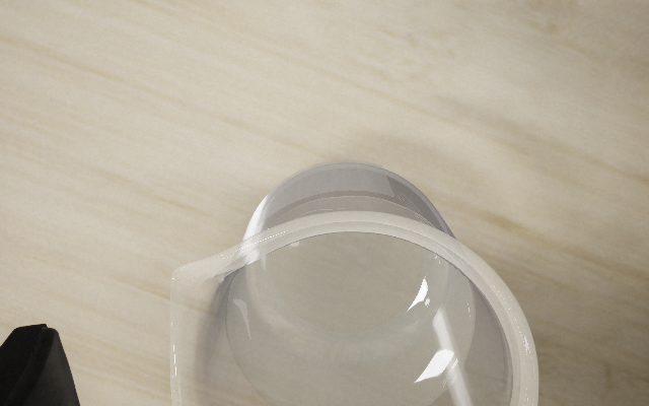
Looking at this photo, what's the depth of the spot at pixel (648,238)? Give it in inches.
Roughly 6.0 inches.
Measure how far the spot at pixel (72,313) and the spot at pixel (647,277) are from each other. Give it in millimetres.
Roughly 124 millimetres.
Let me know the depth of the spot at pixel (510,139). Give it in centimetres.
Roughly 14.9 centimetres.
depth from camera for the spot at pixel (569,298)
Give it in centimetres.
Roughly 15.6 centimetres.
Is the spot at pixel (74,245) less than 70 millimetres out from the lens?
No.
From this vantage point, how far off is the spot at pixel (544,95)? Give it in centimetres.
Roughly 14.8 centimetres.
